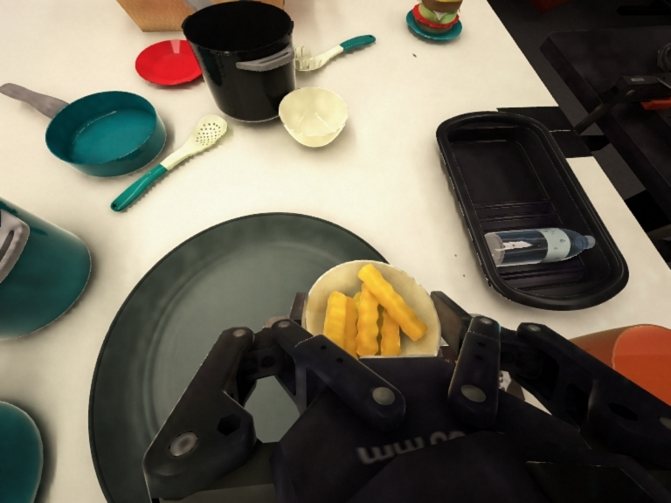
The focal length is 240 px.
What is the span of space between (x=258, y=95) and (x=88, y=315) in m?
0.280

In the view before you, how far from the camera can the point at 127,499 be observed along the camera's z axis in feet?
0.515

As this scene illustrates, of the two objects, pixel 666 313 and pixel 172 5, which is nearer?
pixel 666 313

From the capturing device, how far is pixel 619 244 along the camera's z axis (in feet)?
0.956

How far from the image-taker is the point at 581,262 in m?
0.275

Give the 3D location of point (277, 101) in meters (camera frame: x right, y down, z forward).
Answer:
(-0.070, -0.182, 0.296)

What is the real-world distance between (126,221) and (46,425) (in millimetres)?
184

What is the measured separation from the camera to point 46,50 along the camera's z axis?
354 millimetres

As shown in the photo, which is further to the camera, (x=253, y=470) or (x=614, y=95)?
(x=614, y=95)

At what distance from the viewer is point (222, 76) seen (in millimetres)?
259

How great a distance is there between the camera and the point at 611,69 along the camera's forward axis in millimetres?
392

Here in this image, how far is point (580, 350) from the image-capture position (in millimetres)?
94

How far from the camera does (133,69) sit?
0.350 m

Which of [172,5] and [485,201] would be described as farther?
[172,5]

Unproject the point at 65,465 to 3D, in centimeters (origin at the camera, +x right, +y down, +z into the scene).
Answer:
(-20.4, 16.2, 18.5)

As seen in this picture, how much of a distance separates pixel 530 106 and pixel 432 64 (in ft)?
0.547

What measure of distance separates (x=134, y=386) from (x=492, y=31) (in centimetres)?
72.7
